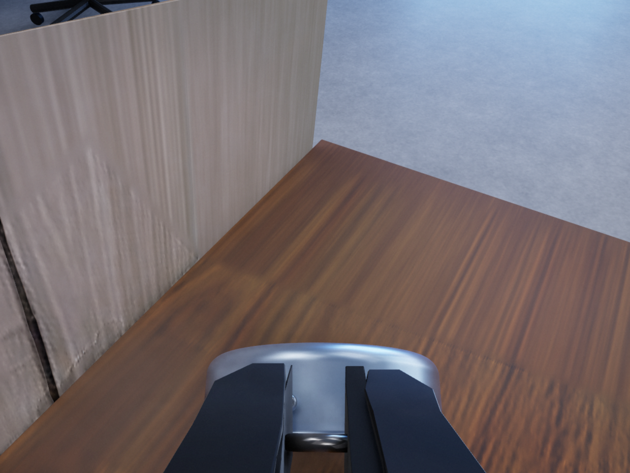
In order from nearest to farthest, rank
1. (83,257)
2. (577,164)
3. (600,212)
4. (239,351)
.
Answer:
1. (239,351)
2. (83,257)
3. (600,212)
4. (577,164)

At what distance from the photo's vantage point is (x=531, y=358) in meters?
0.262

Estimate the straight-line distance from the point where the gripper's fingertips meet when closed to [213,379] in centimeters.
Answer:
8.2

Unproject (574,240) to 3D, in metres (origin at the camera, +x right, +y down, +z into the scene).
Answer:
(0.177, 0.003, 0.322)

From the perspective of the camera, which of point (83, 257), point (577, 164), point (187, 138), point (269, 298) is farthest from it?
point (577, 164)

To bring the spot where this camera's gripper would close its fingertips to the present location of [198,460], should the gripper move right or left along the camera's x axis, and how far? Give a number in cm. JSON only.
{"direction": "left", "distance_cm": 1.7}

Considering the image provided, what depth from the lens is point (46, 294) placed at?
222 mm

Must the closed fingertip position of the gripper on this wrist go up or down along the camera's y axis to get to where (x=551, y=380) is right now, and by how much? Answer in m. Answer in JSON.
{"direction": "down", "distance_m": 0.043}

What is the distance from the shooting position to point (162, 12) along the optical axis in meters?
0.220

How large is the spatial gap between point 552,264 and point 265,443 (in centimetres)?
29.1

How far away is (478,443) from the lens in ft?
0.758

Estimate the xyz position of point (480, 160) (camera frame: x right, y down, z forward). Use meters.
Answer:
(0.536, -0.247, 1.532)

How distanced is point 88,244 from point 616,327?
293mm

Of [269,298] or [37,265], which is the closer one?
[37,265]

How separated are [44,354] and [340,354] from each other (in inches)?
6.65

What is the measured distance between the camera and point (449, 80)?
6.220 ft

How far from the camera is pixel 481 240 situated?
0.324m

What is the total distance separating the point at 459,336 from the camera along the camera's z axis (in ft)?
0.894

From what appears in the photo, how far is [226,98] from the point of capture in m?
0.281

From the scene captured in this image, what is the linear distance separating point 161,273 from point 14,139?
0.409 feet

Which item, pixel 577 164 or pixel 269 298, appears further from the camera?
pixel 577 164

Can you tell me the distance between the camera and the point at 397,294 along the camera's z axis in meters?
0.294

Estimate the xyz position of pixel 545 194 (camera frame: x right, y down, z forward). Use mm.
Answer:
(688, -126, 1411)

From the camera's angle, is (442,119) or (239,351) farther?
(442,119)

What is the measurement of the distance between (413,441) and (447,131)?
5.542 ft

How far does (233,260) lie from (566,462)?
0.713 feet

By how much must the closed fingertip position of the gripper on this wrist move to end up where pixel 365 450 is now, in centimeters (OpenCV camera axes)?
(0.6, -0.4, -2.5)
